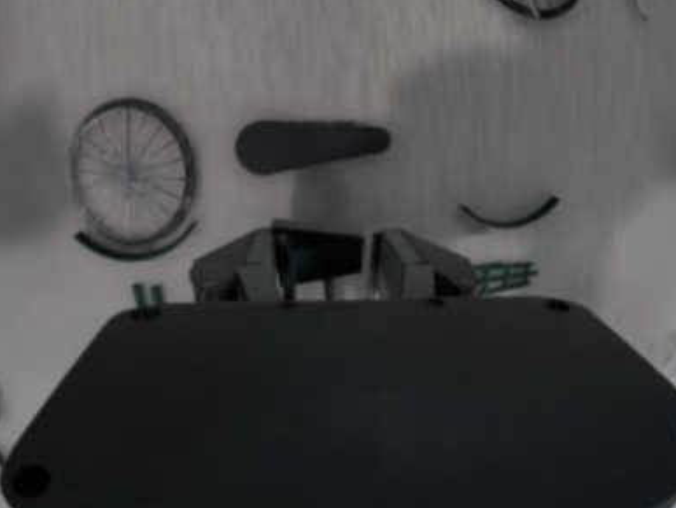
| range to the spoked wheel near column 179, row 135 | 15 cm |
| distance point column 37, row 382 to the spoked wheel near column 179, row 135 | 19 cm |
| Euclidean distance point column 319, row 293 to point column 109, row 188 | 11 cm |
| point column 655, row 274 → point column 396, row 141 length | 20 cm |
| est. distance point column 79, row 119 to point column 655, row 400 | 21 cm |
